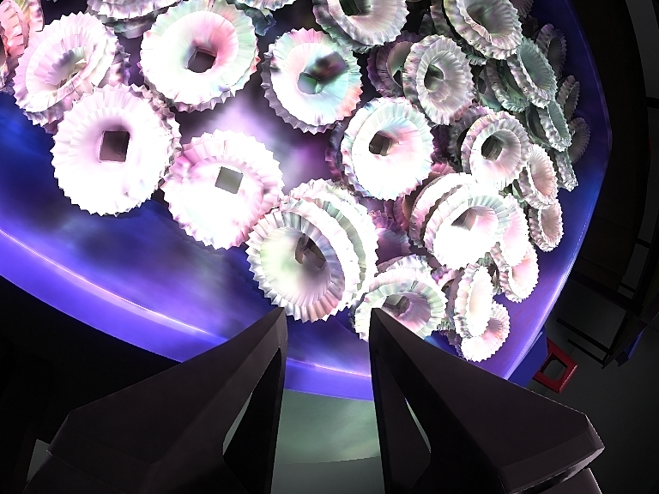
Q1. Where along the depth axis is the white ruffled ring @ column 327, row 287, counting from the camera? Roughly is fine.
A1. Roughly 13 cm.

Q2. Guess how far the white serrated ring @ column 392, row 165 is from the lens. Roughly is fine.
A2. Roughly 18 cm.

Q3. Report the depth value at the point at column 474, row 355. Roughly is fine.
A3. I'd estimate 25 cm.

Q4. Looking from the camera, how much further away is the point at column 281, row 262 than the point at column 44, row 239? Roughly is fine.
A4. About 8 cm.

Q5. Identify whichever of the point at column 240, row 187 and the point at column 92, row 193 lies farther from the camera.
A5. The farther one is the point at column 240, row 187.

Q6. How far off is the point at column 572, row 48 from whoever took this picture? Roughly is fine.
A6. I'd say 16 cm.

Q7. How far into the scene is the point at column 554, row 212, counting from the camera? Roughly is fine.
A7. I'd estimate 24 cm.

